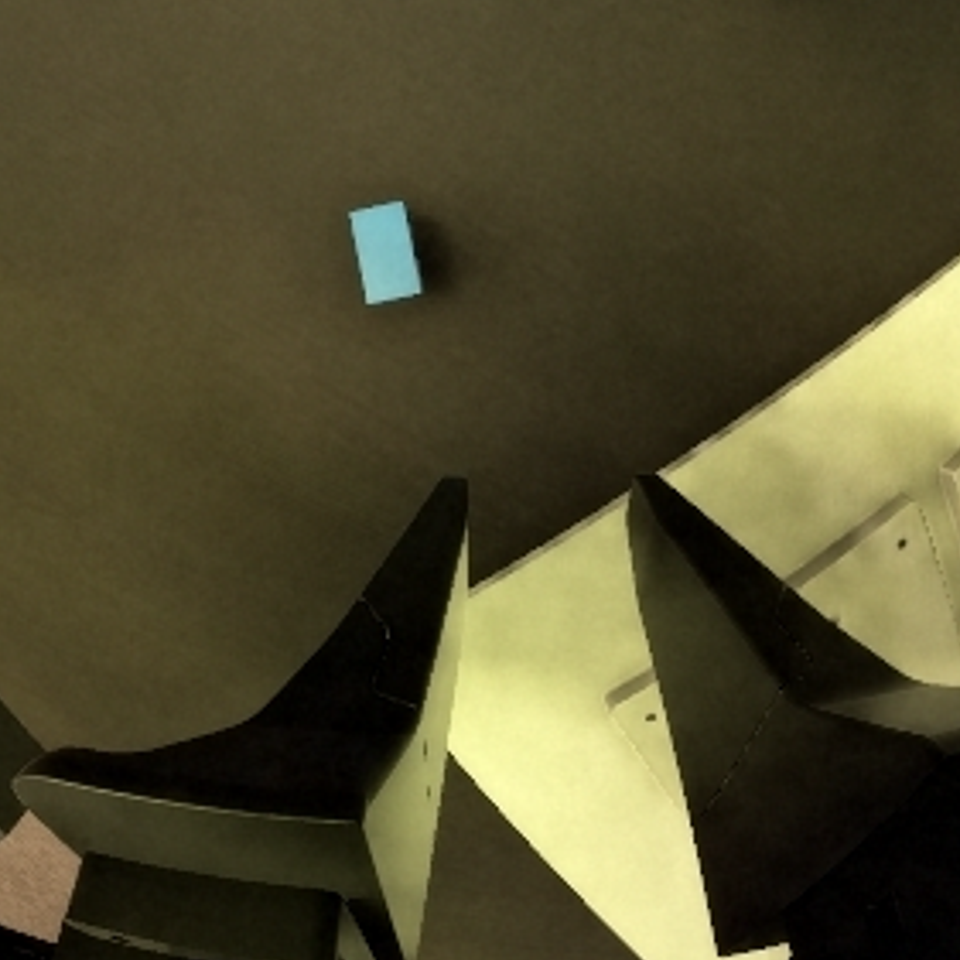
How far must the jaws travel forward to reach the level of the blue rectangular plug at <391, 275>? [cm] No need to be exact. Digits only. 5
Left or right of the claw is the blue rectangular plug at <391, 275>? left
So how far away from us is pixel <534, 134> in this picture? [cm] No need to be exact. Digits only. 17
